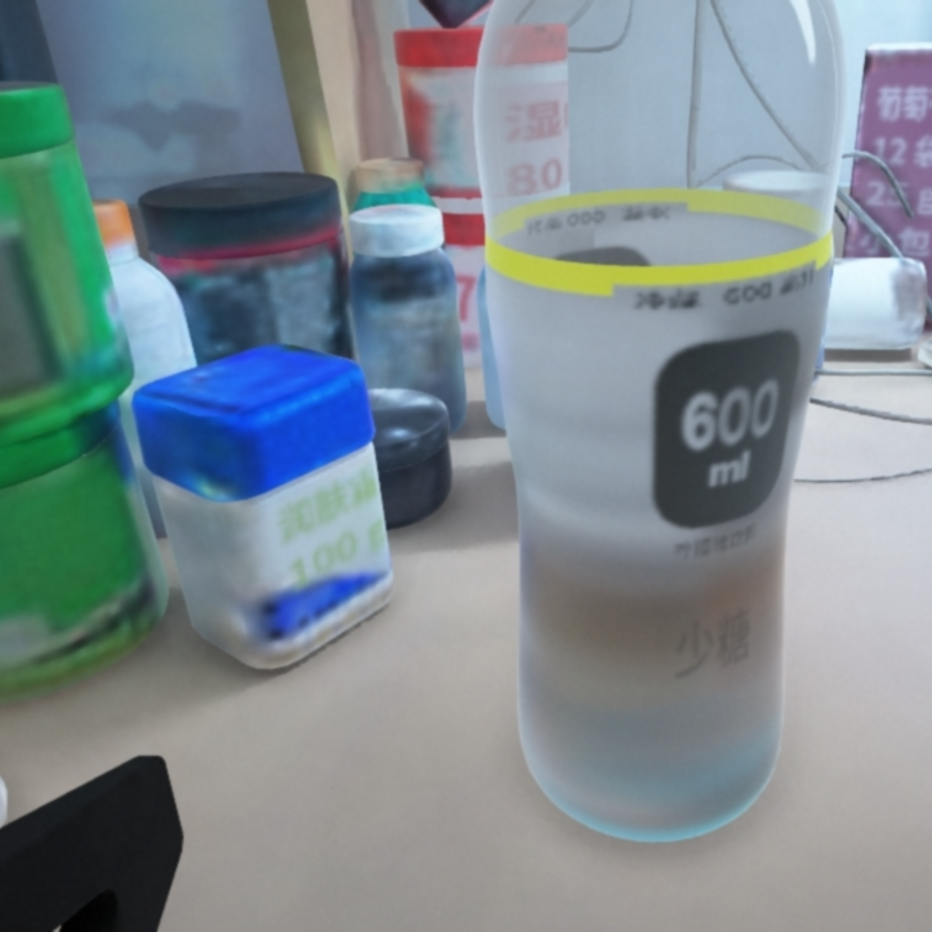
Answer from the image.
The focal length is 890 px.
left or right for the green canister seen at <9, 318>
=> Left.
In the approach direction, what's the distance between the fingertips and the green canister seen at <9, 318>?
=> 15.3 centimeters.
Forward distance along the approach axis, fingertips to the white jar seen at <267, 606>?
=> 15.6 centimeters.
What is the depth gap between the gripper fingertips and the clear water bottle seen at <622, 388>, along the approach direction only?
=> 7.6 centimeters.
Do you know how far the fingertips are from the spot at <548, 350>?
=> 8.8 centimeters.
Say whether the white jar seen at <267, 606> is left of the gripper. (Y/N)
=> Y.
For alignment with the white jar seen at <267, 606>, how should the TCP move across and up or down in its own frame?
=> Left by 9.8 centimeters, then down by 7.1 centimeters.
